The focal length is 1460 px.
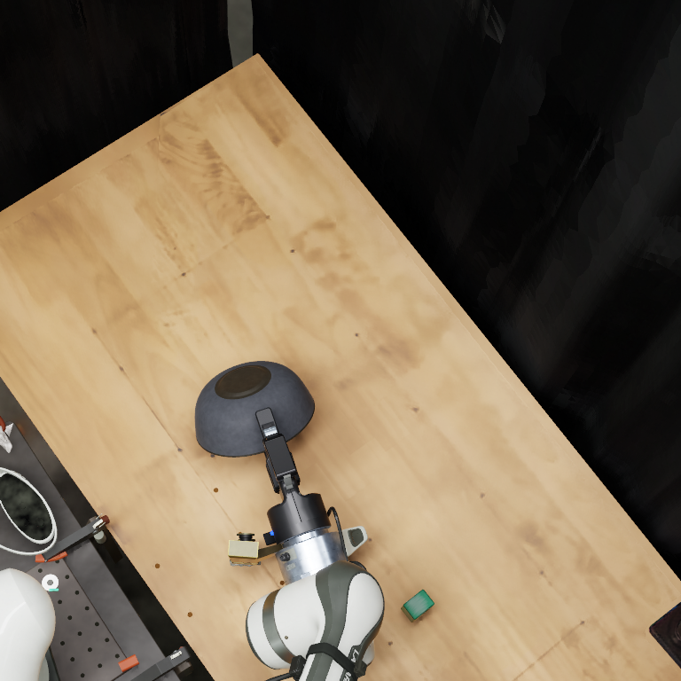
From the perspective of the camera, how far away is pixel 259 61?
88.65 inches

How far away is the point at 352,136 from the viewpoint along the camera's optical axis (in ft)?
7.630

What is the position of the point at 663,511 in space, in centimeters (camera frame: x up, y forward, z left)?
(-23.9, 204.6, -45.2)

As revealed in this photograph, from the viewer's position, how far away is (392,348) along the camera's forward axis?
2.123 meters

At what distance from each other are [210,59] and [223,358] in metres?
0.520

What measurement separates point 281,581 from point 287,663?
24.0 centimetres

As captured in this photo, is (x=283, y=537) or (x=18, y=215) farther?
(x=18, y=215)

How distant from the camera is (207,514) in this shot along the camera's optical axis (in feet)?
6.681

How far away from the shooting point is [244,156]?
2.203 meters

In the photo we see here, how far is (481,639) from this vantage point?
2.004 m

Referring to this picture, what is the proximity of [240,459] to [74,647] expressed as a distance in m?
0.341

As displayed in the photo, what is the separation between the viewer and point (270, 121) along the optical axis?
222.3 cm

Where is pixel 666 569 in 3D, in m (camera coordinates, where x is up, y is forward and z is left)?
(-0.321, 2.047, -0.456)

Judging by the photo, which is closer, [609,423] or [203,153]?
[609,423]

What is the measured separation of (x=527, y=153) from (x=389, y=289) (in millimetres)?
463

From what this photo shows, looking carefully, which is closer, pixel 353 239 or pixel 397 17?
pixel 397 17

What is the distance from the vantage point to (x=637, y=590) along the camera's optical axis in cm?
203.6
